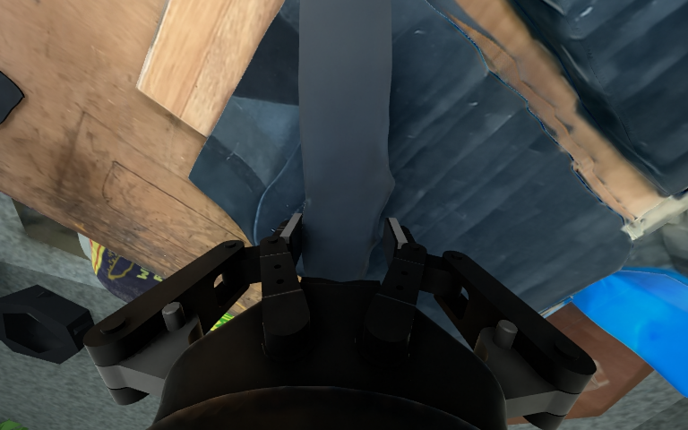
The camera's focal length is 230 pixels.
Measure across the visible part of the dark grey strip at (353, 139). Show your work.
Real size ~ 5.0 cm
Opposite edges: (300, 141), (387, 139)
Size in pixels = sqrt((387 - 300)**2 + (141 - 139)**2) = 87 px
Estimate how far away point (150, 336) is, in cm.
6.7
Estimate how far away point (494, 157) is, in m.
0.177
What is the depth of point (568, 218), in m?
0.196
